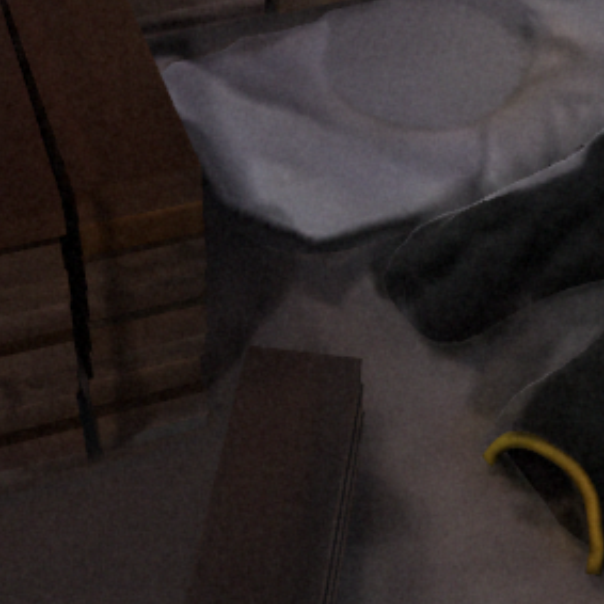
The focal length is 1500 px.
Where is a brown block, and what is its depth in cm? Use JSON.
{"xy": [235, 585], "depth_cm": 51.4}
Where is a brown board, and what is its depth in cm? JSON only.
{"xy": [90, 126], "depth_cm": 54.8}
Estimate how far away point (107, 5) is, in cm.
59.9
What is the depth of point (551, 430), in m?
0.642
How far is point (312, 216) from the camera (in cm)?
72.8
